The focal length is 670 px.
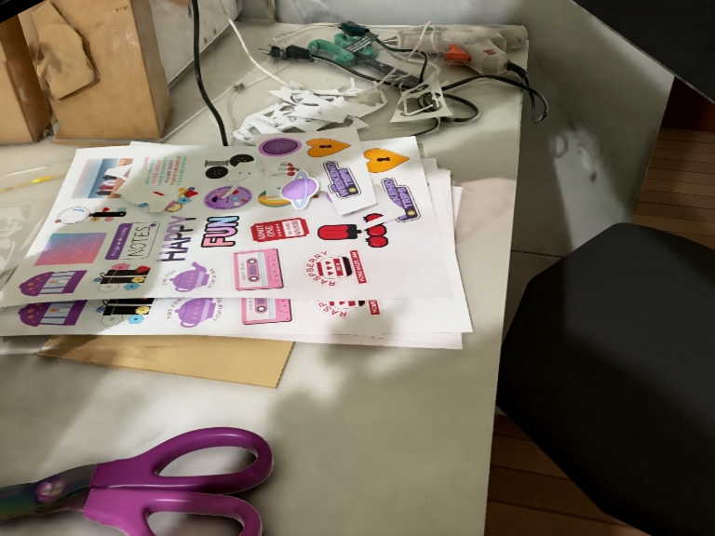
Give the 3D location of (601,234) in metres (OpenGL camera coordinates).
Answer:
(0.335, 0.045, -0.915)

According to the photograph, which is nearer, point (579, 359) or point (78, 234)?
point (78, 234)

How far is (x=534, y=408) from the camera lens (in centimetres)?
67.3

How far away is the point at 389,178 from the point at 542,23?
0.42m

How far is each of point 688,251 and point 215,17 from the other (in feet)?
2.23

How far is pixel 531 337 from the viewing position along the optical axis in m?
0.75

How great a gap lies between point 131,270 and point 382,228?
0.18 meters

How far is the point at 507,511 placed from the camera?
3.630 feet

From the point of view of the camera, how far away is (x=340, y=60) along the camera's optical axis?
0.77m

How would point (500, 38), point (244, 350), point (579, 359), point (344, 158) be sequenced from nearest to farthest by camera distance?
1. point (244, 350)
2. point (344, 158)
3. point (579, 359)
4. point (500, 38)

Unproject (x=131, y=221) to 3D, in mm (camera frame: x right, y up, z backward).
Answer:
(-173, 36, -510)

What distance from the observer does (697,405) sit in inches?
26.39

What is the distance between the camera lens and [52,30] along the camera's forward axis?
564 millimetres

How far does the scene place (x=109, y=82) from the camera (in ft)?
1.96

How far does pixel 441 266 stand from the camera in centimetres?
46.2

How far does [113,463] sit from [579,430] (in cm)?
46.9

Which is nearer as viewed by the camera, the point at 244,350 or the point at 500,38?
the point at 244,350
